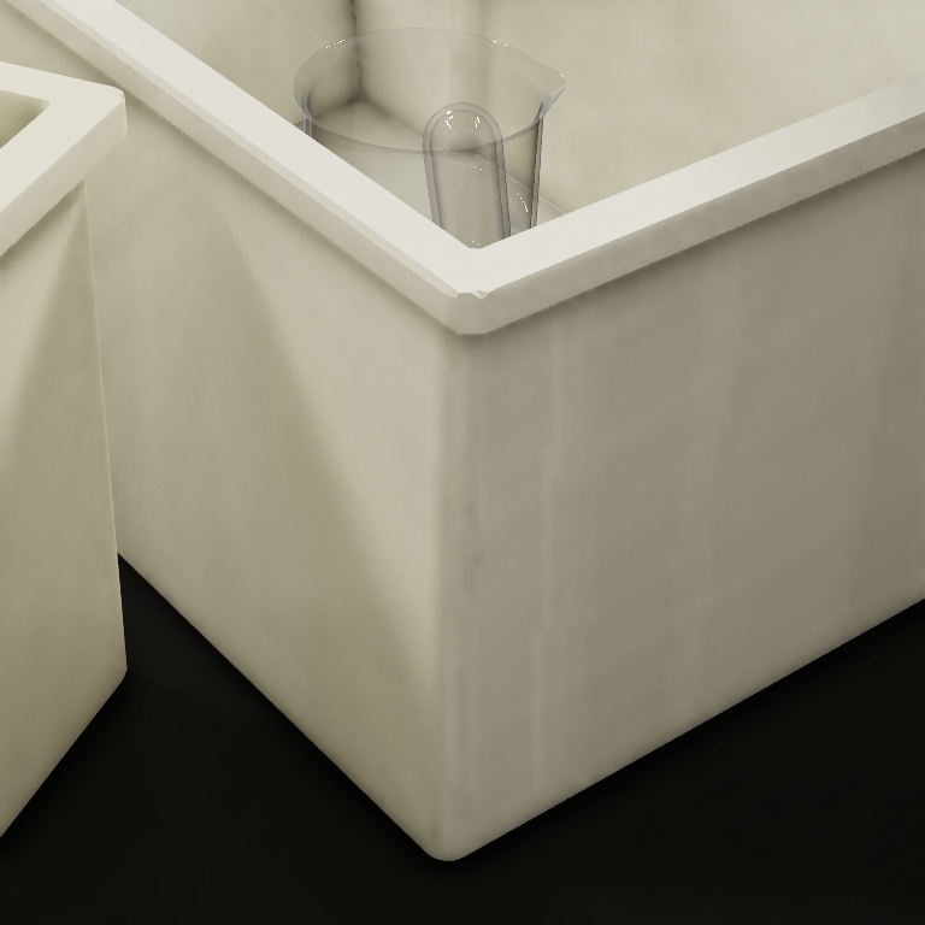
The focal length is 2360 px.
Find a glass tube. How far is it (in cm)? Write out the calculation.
Pixel: (452, 142)
Edge pixels: (426, 179), (505, 172)
Span in pixels = √((505 - 426)² + (179 - 172)²) = 79 px
Real span ≈ 1.1 cm
Distance = focal length · real span / span in pixels = 2360 · 1.1 / 79 = 32.9 cm
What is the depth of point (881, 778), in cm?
40.3
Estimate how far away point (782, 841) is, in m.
0.391
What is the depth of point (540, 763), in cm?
38.4
